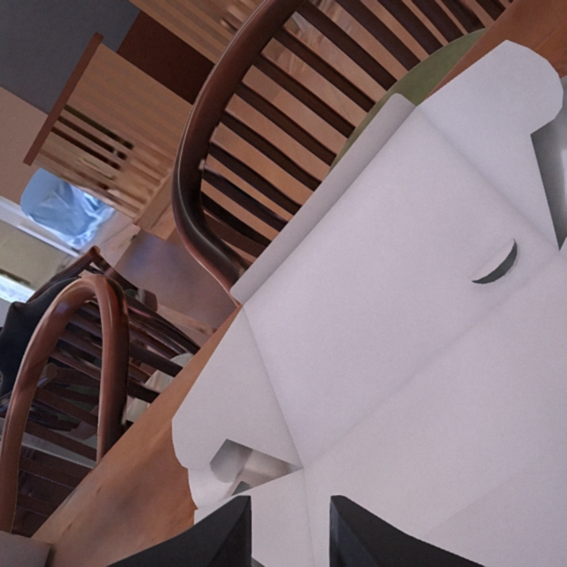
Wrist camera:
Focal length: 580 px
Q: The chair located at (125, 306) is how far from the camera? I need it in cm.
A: Approx. 110.0 cm
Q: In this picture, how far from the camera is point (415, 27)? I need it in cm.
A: Approx. 100.5 cm
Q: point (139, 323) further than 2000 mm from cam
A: No
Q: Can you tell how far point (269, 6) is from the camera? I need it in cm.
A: Approx. 102.9 cm
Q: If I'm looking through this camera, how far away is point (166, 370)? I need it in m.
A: Approx. 1.082 m
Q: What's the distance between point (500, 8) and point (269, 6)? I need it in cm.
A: Approx. 39.7 cm
